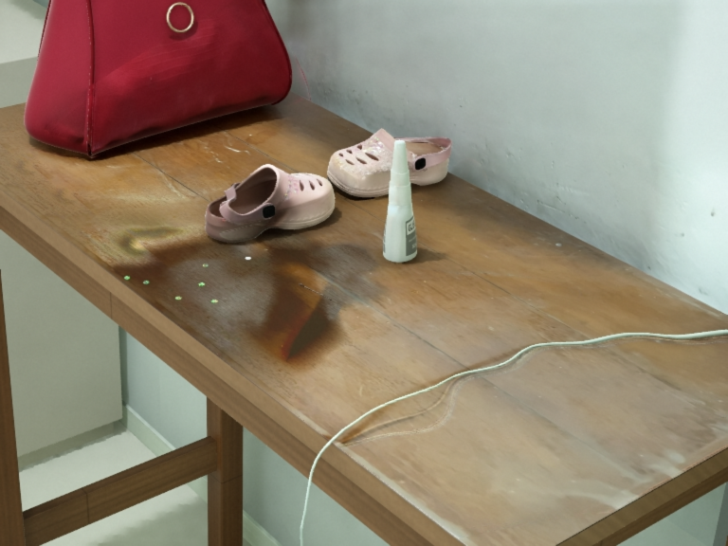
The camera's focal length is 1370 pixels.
Input: More than 2 ft between the camera and the spot at pixel (378, 135)? Write 1 for yes and 0 for no.
Output: 1
Input: Is the distance from the camera to the white cable at (681, 337) greater than the distance to the spot at pixel (411, 467)? Write 1 for yes and 0 for no.
Output: 1
Input: Checking: how far is the spot at pixel (507, 281) from my camera right now (feet)?
Output: 4.7 ft
Input: The pink foam clog at (264, 201) is how far from the camera (feet)?
Output: 5.1 ft
Input: The glue bottle at (401, 214) is how far from the camera (feet)?
Output: 4.7 ft
